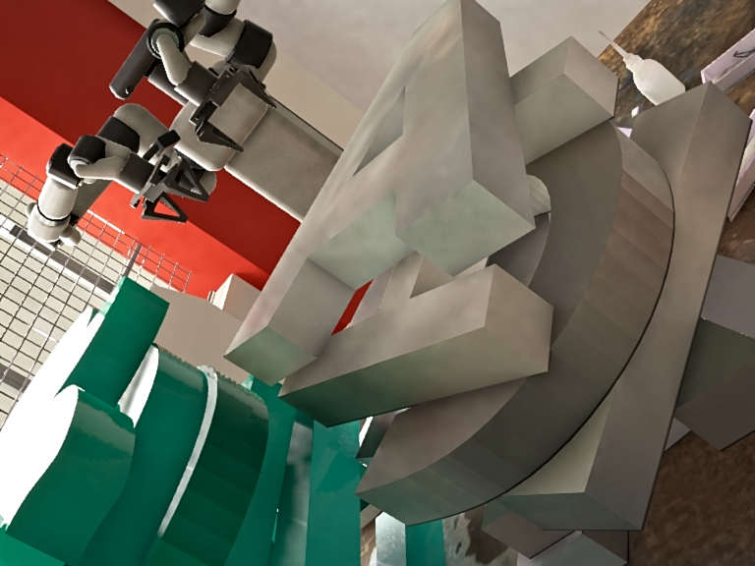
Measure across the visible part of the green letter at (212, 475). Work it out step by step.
Real span ≈ 5.5 cm
Endpoints: (185, 468), (255, 488)
Span in the image = √((255 − 185)² + (488 − 468)²) = 73 px
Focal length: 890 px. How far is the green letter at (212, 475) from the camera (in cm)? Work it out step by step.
Distance = focal length × real span / span in the image = 890 × 5.5 / 73 = 67.1 cm
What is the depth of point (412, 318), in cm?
60.4
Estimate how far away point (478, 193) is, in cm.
52.2
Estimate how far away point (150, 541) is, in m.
0.636
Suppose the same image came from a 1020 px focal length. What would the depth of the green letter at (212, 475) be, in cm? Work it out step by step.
Distance = focal length × real span / span in the image = 1020 × 5.5 / 73 = 76.8 cm
